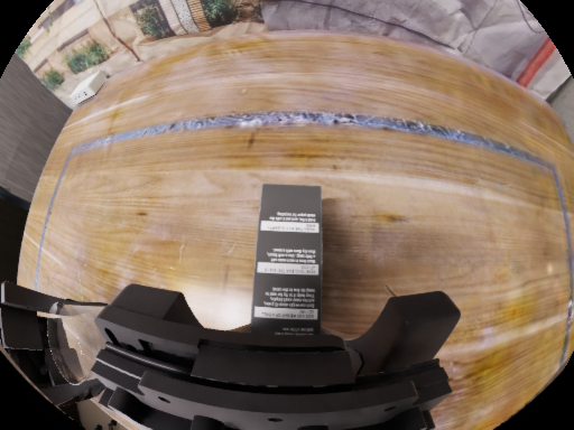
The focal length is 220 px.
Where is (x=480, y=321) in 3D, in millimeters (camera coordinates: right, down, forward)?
(207, 115, 149)

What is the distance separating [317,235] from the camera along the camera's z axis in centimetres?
14.3

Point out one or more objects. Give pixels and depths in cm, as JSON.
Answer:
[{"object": "white box", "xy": [91, 85], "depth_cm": 36.8}, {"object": "golf ball box", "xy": [283, 252], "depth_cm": 13.8}]

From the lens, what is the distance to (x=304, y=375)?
0.03 meters

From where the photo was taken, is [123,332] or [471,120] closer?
[123,332]

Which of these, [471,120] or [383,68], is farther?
[383,68]

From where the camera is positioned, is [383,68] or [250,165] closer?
[250,165]

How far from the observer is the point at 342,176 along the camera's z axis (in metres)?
0.22

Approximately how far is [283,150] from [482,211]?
24.9cm

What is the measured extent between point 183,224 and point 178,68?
344 mm

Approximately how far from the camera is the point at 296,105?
0.26 m

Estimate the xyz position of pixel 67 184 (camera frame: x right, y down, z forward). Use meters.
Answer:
(-0.464, -0.065, 0.294)

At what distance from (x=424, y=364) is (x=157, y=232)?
265mm

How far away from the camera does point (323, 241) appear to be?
0.658 ft

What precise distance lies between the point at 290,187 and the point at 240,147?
122 mm

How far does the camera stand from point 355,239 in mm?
197

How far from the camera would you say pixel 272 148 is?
23.9 centimetres

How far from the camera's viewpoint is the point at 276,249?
139 millimetres
